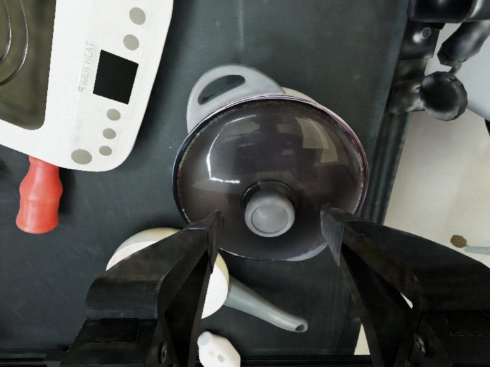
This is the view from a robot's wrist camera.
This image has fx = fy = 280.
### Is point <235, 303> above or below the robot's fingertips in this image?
below

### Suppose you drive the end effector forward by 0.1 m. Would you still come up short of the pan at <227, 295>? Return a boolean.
false

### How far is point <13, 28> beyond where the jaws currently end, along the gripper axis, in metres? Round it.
approx. 0.05 m

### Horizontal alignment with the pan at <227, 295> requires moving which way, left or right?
left

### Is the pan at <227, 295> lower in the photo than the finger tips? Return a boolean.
true

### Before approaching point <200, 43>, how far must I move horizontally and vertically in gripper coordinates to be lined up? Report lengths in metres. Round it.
left by 0.05 m, up by 0.08 m

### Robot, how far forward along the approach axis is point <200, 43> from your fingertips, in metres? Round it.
approx. 0.08 m

